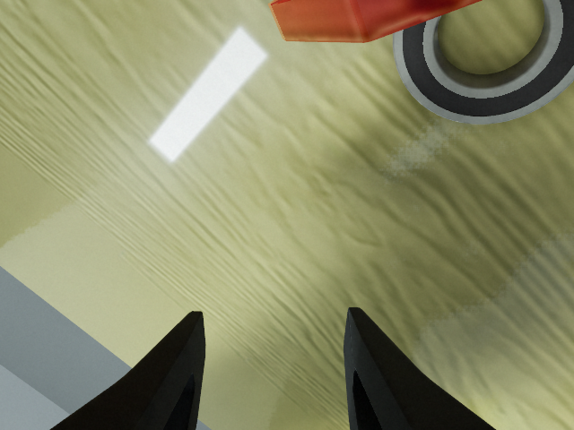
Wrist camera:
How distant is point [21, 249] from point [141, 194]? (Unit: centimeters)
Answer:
The distance is about 14 cm.
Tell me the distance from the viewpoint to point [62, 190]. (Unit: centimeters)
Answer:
Estimated at 26 cm.
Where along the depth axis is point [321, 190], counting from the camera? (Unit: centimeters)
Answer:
20 cm or so.
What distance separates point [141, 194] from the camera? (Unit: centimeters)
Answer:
I'd say 24 cm.
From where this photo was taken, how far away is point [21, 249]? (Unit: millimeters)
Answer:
It's roughly 316 mm from the lens.
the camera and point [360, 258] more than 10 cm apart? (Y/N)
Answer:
Y.
